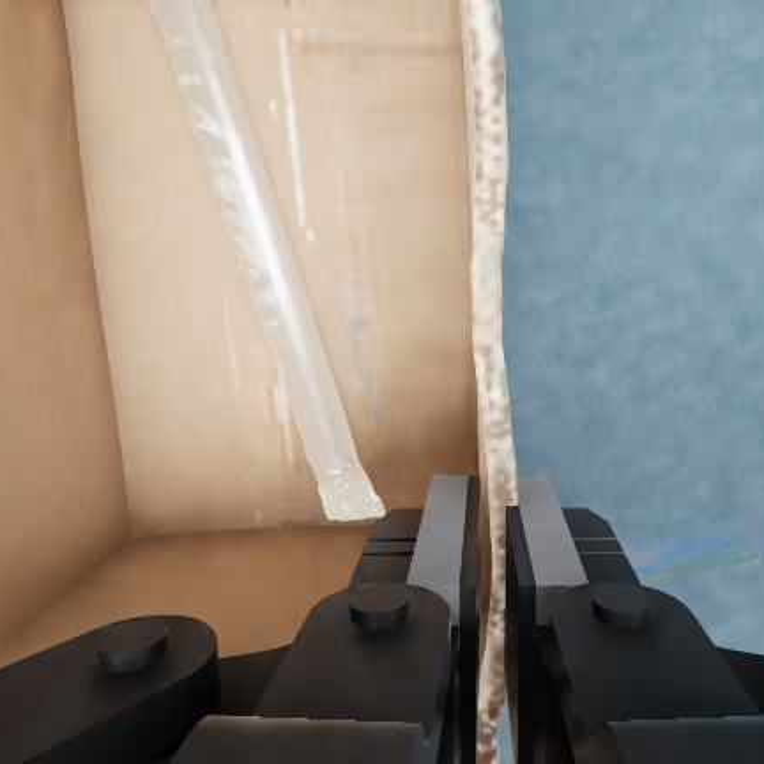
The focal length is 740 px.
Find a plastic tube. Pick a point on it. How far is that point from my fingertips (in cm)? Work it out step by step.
Where the fingertips would meet: pixel (491, 560), depth ≈ 10.1 cm
Plastic tube: pixel (195, 66), depth ≈ 21.4 cm
Ahead = object depth - fingertip depth = 21.4 - 10.1 = 11.3 cm
Right of the fingertips ≈ -8.3 cm
Down from the fingertips ≈ -11.6 cm
Total distance = sqrt(ahead^2 + right^2 + down^2) = sqrt(11.3^2 + (-8.3)^2 + (-11.6)^2) = 18.2 cm
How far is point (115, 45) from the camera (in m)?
0.225
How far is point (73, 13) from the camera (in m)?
0.224
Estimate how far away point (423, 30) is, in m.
0.223
